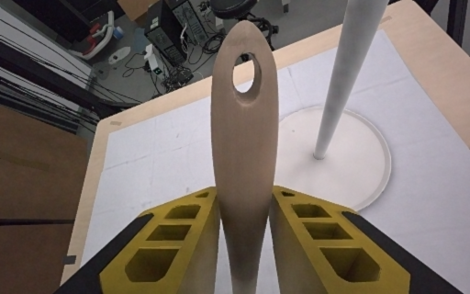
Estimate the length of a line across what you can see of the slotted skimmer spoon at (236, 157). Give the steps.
Actual size ≈ 2.4 cm
Endpoints: (212, 157), (276, 157)
Apparent size = 276 - 212 = 64 px
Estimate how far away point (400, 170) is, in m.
0.29
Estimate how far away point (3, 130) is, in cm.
123.7
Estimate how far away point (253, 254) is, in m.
0.09
